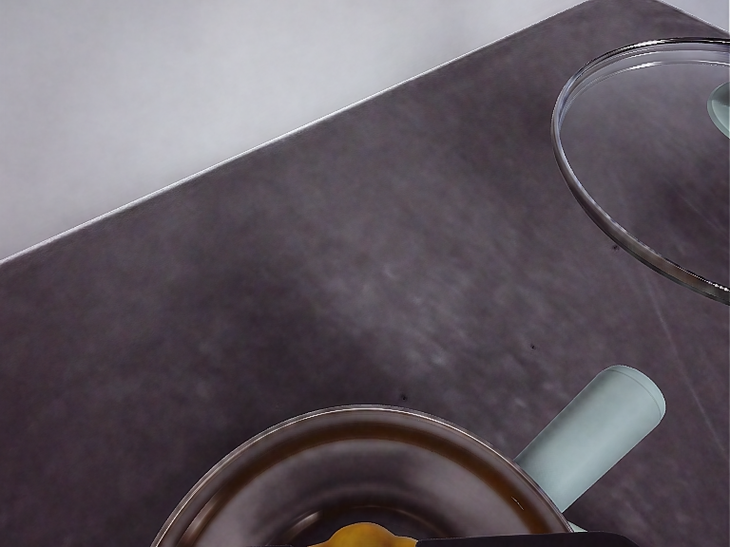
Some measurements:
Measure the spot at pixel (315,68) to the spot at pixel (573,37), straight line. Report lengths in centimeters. Roughly 33.4 cm
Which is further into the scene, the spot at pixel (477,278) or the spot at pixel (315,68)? The spot at pixel (315,68)
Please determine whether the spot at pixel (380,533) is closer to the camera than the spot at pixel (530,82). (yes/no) Yes
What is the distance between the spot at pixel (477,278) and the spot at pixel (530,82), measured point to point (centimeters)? Roughly 27.8 cm
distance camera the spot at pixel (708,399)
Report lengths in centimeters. Roughly 35.3 cm
